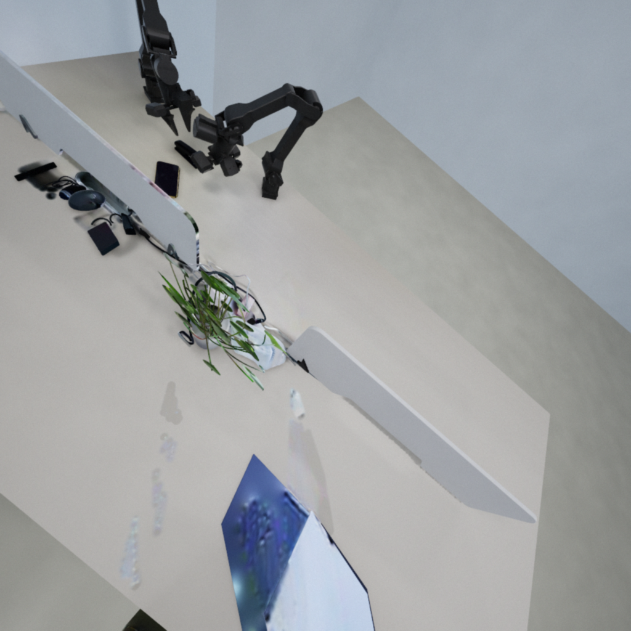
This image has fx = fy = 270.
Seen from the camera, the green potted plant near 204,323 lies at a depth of 65.0 cm.
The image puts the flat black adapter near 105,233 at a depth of 82.3 cm.
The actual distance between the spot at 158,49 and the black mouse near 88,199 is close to 49.6 cm.
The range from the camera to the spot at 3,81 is 75.1 cm.
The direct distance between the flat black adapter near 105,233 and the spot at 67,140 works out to 26.6 cm.
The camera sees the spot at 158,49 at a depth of 80.4 cm.
